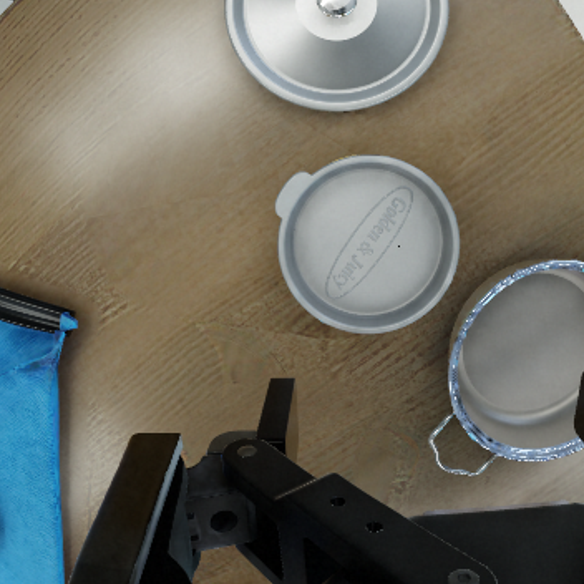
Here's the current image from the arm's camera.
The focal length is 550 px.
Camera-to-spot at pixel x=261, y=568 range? 106 millimeters
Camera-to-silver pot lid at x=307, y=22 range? 220 millimeters
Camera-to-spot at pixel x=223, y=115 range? 238 millimeters
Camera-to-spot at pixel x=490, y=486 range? 278 millimeters
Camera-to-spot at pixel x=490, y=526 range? 85 millimeters
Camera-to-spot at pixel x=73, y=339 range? 273 millimeters
